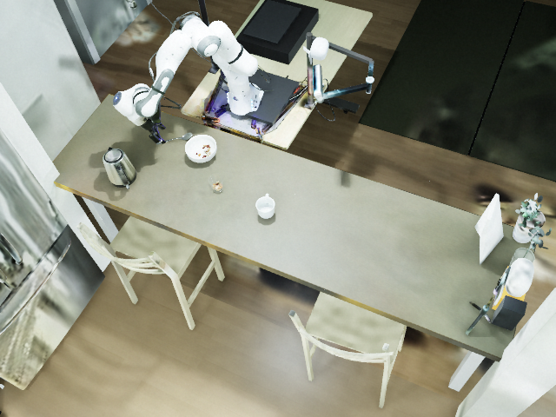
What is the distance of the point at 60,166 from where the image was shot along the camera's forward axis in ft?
9.67

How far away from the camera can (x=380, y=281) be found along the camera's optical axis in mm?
2470

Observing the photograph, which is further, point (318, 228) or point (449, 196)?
point (449, 196)

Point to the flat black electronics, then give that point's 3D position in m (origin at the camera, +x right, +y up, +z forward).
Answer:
(274,16), at (-0.019, 1.185, 3.438)

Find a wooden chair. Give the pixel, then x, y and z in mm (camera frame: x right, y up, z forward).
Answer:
(163, 244), at (-612, -193, 2992)

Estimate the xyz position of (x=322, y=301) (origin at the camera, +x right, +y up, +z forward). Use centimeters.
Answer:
(22.0, -46.0, 274.8)

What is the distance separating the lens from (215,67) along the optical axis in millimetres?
3342

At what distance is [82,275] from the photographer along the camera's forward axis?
10.853 feet

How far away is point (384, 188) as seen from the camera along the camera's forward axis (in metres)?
2.74

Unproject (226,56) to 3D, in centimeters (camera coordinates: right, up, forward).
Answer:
(-25.0, 73.8, 270.4)

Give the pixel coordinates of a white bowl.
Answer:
(193, 146)

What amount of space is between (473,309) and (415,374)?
0.92 metres

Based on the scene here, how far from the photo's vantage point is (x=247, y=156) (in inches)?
114.39

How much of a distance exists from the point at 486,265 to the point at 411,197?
0.47 metres

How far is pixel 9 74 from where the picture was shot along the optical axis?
10.916ft

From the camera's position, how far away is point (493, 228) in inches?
92.29

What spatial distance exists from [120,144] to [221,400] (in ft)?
4.98

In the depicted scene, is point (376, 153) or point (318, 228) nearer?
point (318, 228)

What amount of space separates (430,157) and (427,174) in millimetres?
149

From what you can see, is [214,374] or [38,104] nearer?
[214,374]
